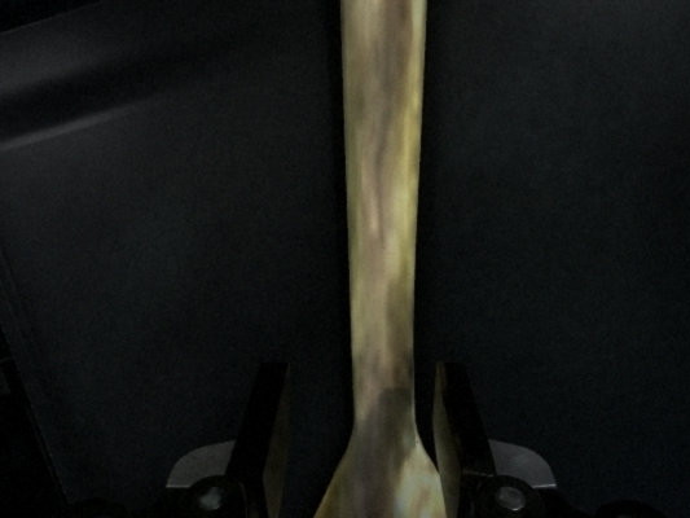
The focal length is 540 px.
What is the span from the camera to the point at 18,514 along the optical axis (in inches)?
9.31

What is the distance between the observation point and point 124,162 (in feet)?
0.538

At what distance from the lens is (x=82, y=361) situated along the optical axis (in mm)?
174

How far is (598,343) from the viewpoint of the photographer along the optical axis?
16.2 cm

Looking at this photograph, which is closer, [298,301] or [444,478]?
[444,478]

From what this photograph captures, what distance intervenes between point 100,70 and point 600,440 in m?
0.189

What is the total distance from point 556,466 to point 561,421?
0.050 feet

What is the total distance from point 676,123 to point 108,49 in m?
0.166

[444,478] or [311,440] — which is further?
[311,440]

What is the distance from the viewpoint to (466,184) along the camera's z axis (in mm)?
158

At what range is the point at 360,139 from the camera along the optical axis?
0.149 metres

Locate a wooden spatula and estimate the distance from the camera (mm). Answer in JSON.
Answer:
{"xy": [390, 157], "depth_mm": 149}

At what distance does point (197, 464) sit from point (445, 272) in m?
0.088

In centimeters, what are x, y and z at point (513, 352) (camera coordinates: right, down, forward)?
(5.2, 2.9, 16.4)

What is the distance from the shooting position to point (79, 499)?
0.584 feet

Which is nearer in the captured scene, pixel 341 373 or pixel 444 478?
pixel 444 478

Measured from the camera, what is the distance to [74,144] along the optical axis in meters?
0.164

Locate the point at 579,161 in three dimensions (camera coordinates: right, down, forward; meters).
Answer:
(0.068, -0.028, 0.155)
